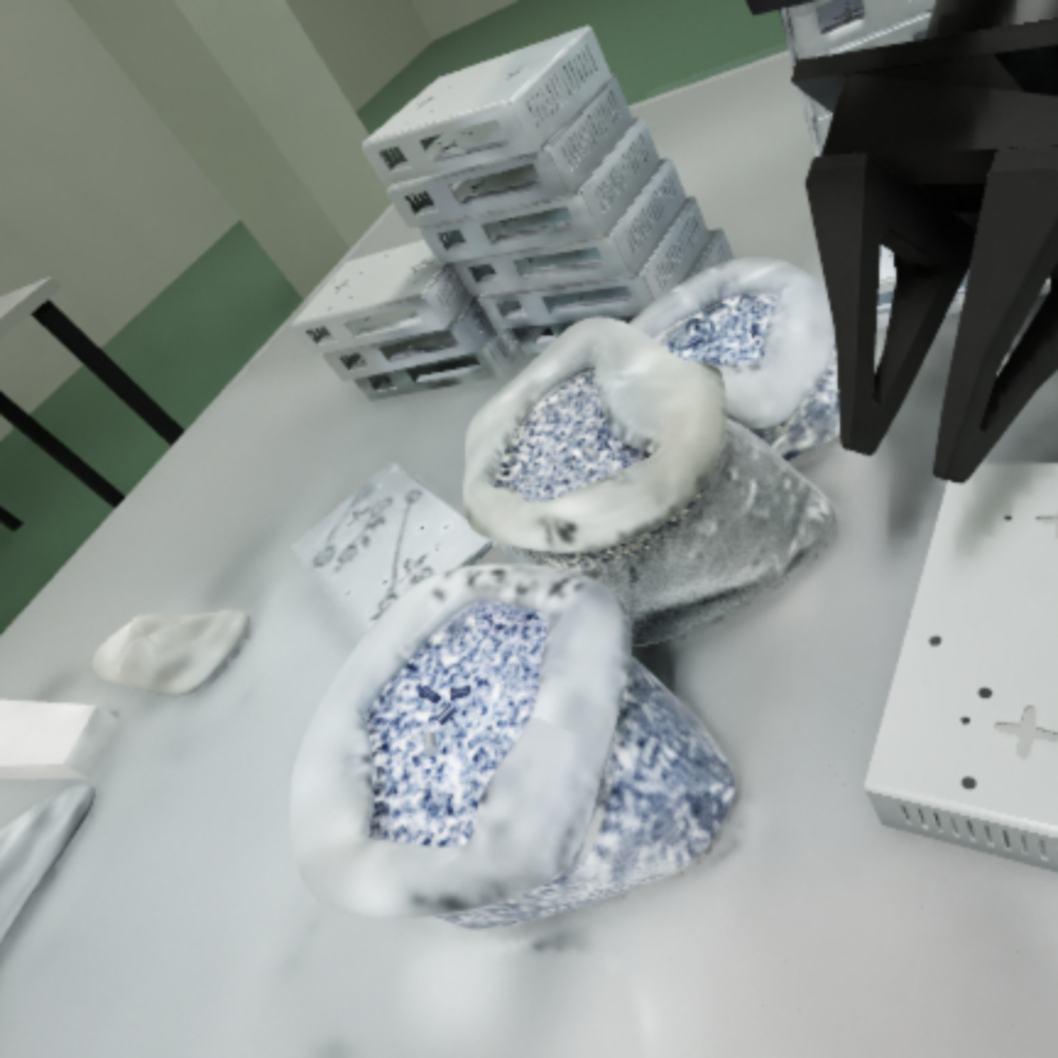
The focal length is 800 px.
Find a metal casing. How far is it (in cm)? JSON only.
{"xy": [493, 96], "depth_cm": 42.2}
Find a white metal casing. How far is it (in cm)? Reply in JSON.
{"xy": [1054, 686], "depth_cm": 23.3}
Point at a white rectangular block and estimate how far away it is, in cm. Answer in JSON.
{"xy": [37, 755], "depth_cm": 46.3}
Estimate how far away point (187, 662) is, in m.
0.468
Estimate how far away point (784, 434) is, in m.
0.377
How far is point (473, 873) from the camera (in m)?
0.237
